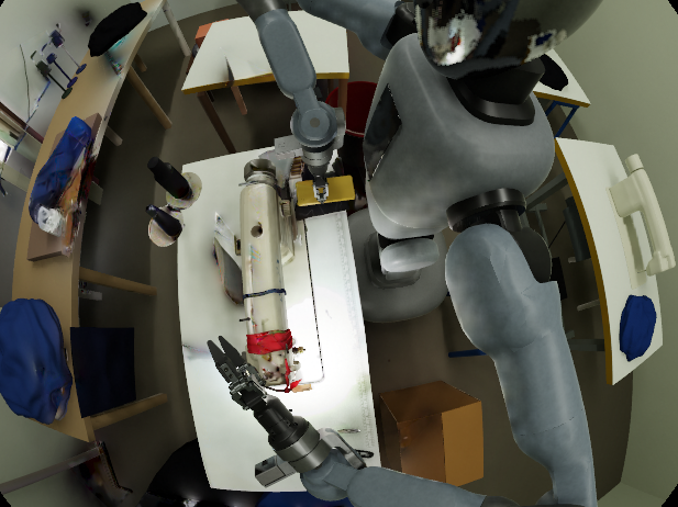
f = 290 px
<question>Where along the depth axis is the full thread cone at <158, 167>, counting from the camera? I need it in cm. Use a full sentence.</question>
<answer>Measured from the camera, the full thread cone at <158, 167> is 53.0 cm away.</answer>
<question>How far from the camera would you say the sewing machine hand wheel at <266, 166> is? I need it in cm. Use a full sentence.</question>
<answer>The range from the camera to the sewing machine hand wheel at <266, 166> is 63.7 cm.</answer>
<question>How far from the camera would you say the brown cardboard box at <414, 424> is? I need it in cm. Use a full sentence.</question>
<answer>The brown cardboard box at <414, 424> is at a depth of 91.3 cm.</answer>
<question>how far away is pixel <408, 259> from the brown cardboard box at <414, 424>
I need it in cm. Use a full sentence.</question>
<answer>The direct distance between the brown cardboard box at <414, 424> and pixel <408, 259> works out to 70.2 cm.</answer>
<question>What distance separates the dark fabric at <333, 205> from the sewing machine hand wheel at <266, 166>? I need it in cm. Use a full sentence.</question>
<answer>Between the dark fabric at <333, 205> and the sewing machine hand wheel at <266, 166>, the distance is 24.4 cm.</answer>
